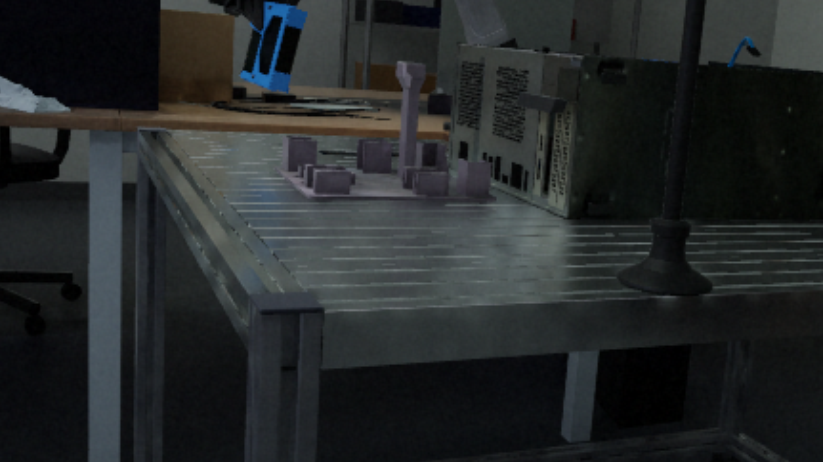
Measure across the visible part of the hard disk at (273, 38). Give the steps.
Actual size: about 11.1 cm
Opposite edges: (262, 87), (282, 3)
Size in the image = sqrt((282 - 262)^2 + (87 - 3)^2) = 86 px
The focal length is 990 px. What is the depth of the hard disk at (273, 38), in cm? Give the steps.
Depth = focal length * actual size / size in the image = 990 * 11.1 / 86 = 127.8 cm
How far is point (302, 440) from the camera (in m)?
0.649
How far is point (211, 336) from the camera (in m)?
2.894
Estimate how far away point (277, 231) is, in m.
0.859
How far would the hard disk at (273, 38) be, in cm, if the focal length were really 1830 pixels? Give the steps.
Depth = focal length * actual size / size in the image = 1830 * 11.1 / 86 = 236.2 cm
